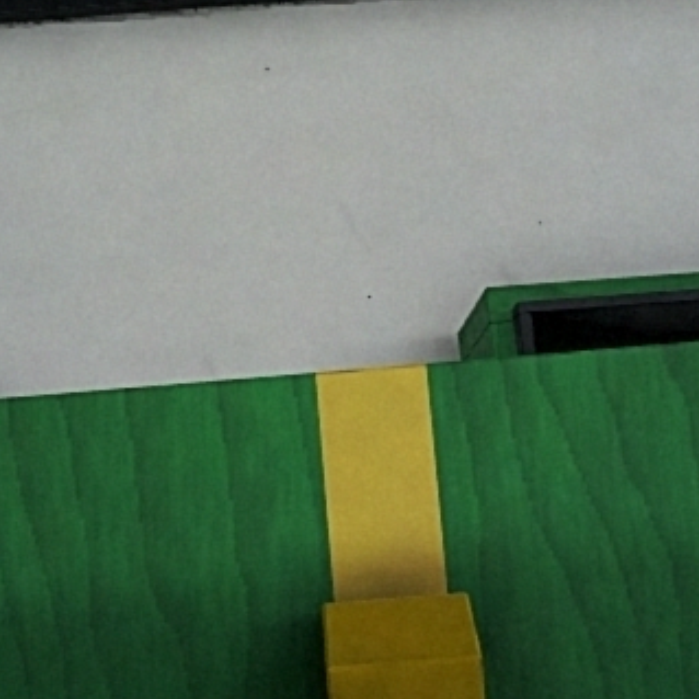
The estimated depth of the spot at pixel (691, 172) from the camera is twenty-six centimetres.
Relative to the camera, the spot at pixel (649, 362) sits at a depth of thirteen centimetres.
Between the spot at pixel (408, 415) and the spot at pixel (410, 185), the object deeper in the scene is the spot at pixel (410, 185).
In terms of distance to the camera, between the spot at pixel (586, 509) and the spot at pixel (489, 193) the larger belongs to the spot at pixel (489, 193).
